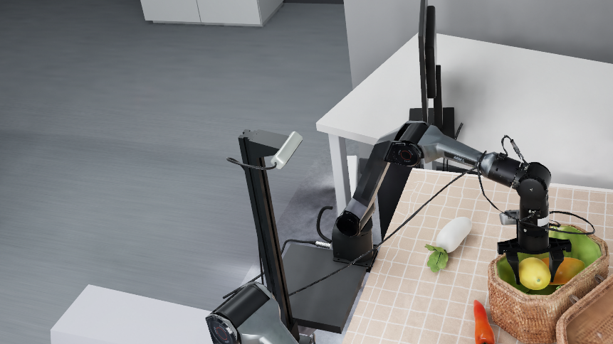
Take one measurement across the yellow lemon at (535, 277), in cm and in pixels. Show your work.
Physical size ≈ 6.5 cm
Edges: (535, 258), (535, 289)
Size in pixels = 289 - 258 = 31 px
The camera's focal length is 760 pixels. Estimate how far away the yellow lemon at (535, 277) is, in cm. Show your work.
Depth = focal length * physical size / size in pixels = 760 * 6.5 / 31 = 159.4 cm
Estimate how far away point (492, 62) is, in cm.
263.1
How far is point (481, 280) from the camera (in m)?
1.734
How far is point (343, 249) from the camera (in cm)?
182.4
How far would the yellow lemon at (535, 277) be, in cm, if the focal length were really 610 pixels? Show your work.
Depth = focal length * physical size / size in pixels = 610 * 6.5 / 31 = 127.9 cm
